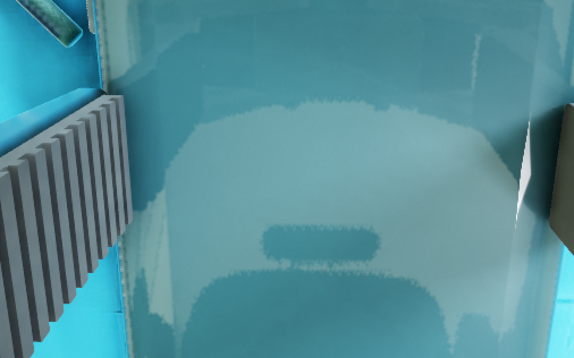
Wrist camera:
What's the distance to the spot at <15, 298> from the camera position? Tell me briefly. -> The camera is 0.067 metres from the spot at <15, 298>.
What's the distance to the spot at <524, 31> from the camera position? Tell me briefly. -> The camera is 0.095 metres from the spot at <524, 31>.
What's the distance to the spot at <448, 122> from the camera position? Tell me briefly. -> The camera is 0.100 metres from the spot at <448, 122>.
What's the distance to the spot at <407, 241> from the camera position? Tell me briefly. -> The camera is 0.107 metres from the spot at <407, 241>.
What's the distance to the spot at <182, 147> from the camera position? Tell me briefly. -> The camera is 0.104 metres from the spot at <182, 147>.
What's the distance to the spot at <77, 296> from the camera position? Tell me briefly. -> The camera is 0.137 metres from the spot at <77, 296>.
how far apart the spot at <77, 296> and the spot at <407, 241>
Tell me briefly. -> roughly 0.070 metres
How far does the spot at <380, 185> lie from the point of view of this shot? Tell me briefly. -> 0.104 metres.
